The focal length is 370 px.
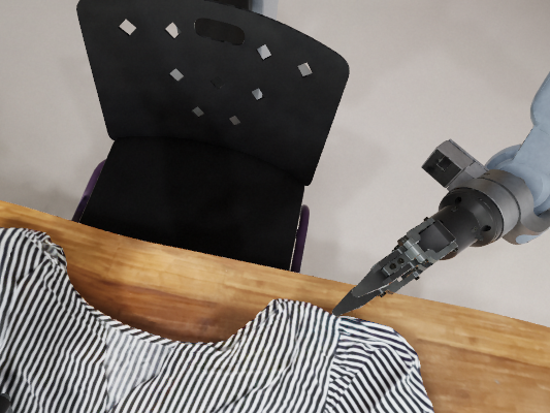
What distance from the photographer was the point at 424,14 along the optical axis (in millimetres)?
1775

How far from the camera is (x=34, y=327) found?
374mm

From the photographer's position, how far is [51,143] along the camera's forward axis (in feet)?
4.245

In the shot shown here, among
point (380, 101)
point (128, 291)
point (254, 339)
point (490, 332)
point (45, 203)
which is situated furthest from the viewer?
point (380, 101)

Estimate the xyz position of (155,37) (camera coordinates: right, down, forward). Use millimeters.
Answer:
(-209, -294, 635)

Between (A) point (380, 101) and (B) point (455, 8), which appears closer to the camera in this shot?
(A) point (380, 101)

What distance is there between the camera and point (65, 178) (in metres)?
1.253

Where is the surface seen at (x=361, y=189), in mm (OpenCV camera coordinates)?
(322, -64, 1382)

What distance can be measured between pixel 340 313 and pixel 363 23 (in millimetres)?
1666

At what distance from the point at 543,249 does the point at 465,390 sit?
1226mm

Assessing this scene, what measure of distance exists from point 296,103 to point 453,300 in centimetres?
95.6

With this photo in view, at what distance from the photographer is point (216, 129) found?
0.811m

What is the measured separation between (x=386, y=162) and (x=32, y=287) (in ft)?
4.234

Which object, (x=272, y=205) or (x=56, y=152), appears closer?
(x=272, y=205)

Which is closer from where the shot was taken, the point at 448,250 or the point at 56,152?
the point at 448,250

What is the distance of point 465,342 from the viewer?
17.68 inches

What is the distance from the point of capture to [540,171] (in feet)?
1.396

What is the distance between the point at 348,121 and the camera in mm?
1490

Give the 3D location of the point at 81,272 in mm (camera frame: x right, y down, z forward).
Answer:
(-231, 78, 430)

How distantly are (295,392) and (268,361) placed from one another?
0.039m

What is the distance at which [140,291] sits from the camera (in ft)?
1.410

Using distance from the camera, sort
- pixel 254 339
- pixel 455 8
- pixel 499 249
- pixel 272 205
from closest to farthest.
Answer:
pixel 254 339 → pixel 272 205 → pixel 499 249 → pixel 455 8

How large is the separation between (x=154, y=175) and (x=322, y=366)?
580 millimetres
